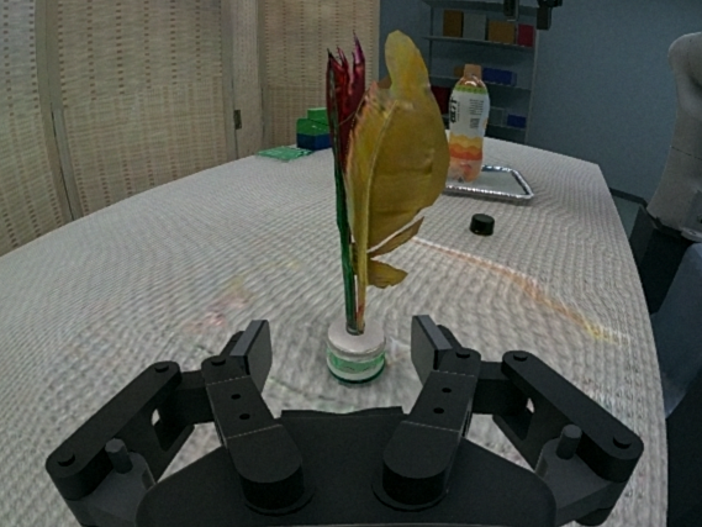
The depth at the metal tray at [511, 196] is 20.9 in.
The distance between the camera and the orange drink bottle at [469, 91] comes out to 20.3 in.
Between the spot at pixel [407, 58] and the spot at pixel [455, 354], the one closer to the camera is the spot at pixel [455, 354].
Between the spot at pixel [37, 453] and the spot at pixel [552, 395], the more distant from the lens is the spot at pixel [37, 453].
